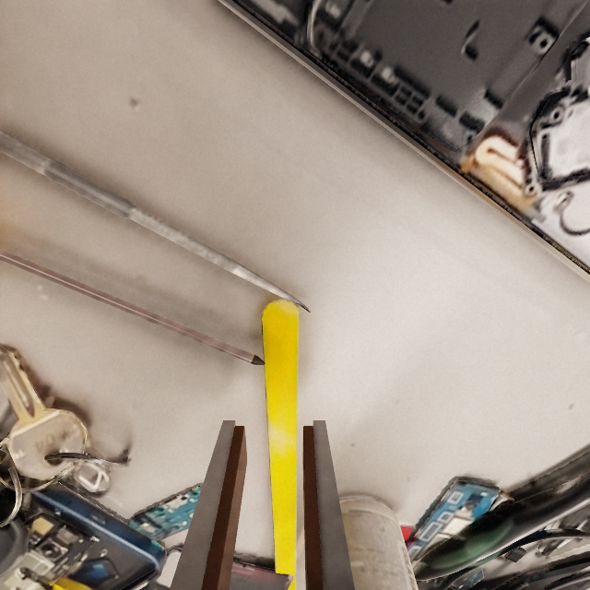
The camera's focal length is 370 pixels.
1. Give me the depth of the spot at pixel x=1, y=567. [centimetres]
Around 14.3 cm
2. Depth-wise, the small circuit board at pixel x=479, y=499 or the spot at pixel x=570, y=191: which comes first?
The spot at pixel x=570, y=191
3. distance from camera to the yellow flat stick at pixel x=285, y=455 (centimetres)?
Around 14.1 cm
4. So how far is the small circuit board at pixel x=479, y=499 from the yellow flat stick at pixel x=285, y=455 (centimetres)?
Around 8.4 cm
